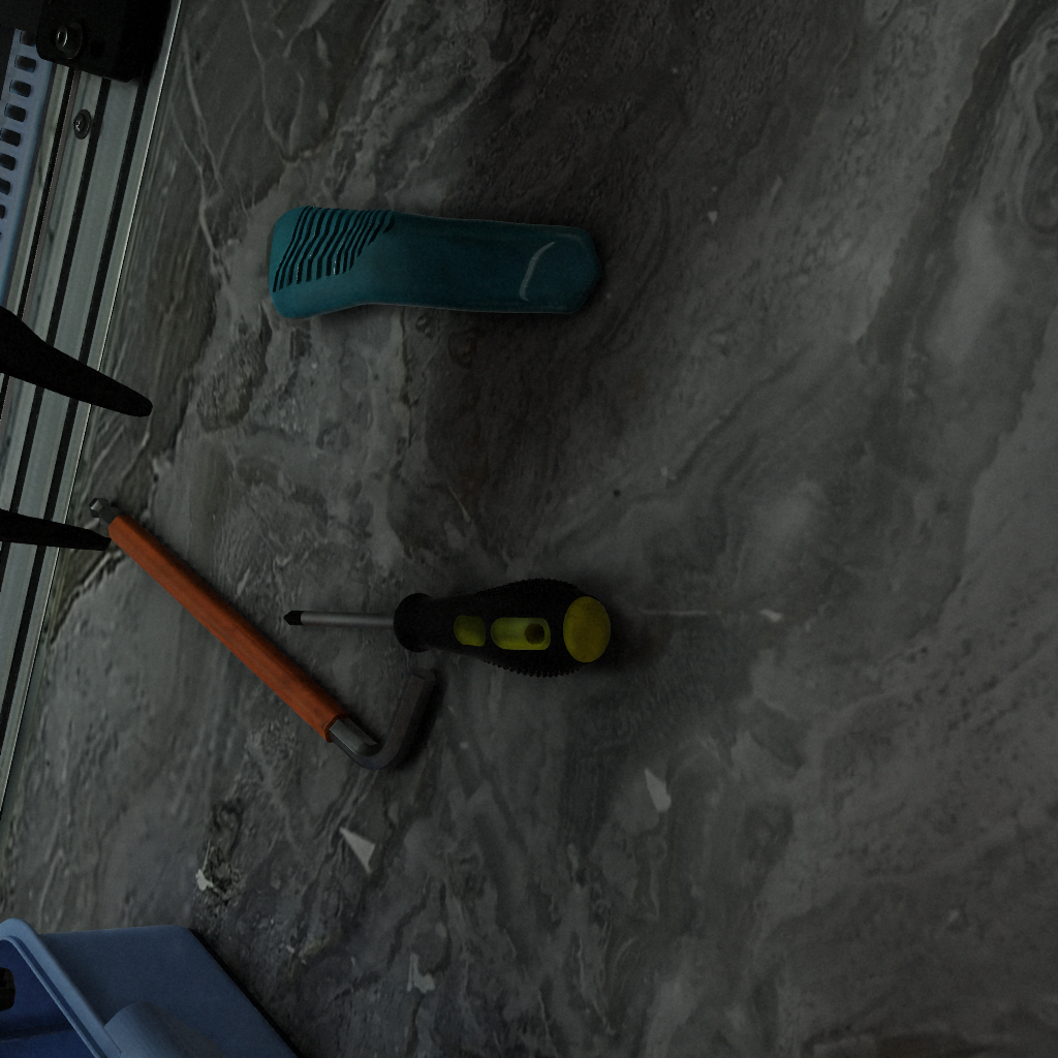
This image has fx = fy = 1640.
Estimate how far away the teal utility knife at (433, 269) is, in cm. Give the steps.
Actual size ~ 2.9 cm
Edge pixels: (432, 216), (434, 307)
Size in the image = sqrt((434 - 432)**2 + (307 - 216)**2) = 91 px
Depth = focal length * actual size / size in the image = 1640 * 2.9 / 91 = 52.3 cm
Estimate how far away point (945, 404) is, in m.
0.397
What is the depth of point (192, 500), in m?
0.623
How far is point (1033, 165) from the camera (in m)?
0.384
